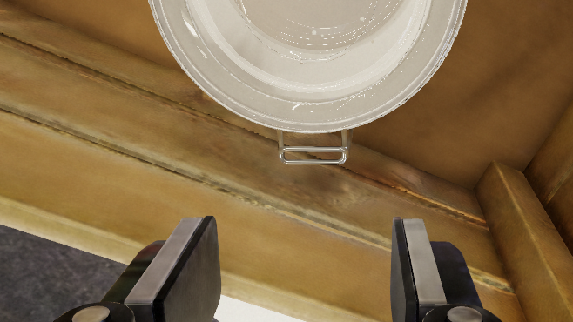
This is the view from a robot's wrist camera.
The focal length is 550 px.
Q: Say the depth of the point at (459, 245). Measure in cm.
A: 24.2
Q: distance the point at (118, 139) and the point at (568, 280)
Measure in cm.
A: 18.1
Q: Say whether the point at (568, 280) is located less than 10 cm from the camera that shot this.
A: Nope.
